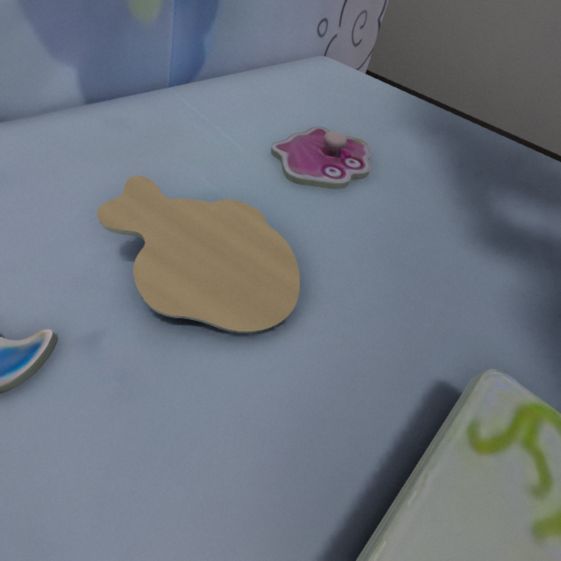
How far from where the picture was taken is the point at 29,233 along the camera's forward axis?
0.120 metres

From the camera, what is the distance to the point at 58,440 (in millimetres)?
79

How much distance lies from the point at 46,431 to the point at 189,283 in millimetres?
54

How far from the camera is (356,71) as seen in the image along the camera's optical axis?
0.928 ft

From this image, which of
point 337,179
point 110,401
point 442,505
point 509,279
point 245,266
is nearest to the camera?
point 442,505

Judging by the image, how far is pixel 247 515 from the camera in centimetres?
7.4

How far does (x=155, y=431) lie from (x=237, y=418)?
22 millimetres

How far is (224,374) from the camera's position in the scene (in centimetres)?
9.5

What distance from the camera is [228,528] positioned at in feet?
0.238

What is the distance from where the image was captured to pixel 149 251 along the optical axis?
0.099 m

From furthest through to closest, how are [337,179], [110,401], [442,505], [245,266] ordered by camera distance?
[337,179]
[245,266]
[110,401]
[442,505]

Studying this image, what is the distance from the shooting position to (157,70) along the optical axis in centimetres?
20.4

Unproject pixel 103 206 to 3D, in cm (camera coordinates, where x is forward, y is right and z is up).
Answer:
(9.9, -5.7, 2.4)

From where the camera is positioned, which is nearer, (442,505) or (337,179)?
(442,505)

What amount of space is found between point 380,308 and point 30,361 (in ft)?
0.378

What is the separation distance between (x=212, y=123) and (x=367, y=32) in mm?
259

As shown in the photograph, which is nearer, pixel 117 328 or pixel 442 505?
pixel 442 505

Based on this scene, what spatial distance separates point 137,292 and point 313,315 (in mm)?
64

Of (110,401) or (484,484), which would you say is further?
(110,401)

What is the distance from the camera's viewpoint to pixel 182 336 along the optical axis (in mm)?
101

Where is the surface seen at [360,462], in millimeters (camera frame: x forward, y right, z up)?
(85, 22, -51)

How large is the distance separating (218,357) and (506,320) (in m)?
0.114

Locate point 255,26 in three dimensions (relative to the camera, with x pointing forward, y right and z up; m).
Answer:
(0.234, -0.019, 0.195)
